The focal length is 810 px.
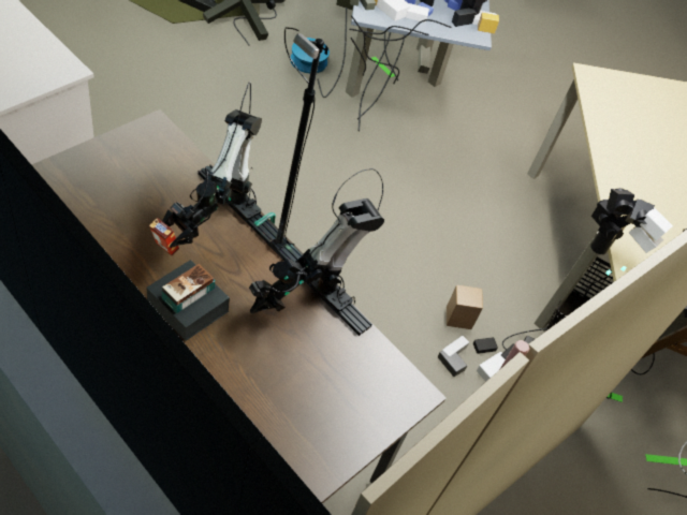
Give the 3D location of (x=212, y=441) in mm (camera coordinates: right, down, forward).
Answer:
(-231, 324, 1419)

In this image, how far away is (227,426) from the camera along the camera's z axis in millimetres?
1316

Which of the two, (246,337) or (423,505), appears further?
(246,337)

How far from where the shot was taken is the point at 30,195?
155.5cm

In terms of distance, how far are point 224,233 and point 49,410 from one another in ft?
3.516

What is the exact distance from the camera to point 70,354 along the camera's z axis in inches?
77.43

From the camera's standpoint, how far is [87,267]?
1493 millimetres

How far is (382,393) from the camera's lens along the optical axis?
261.3 centimetres

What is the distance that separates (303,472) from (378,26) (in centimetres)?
226.4

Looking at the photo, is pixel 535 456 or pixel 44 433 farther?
pixel 535 456

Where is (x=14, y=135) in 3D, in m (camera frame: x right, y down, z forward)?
(-1.329, -0.492, 3.255)

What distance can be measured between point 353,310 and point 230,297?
424mm

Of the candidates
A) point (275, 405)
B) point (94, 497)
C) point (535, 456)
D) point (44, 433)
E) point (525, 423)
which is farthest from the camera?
point (535, 456)

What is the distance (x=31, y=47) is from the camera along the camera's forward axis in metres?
3.342

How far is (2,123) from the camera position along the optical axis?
3171 mm

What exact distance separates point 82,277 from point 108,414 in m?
0.535

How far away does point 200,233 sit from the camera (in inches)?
113.83
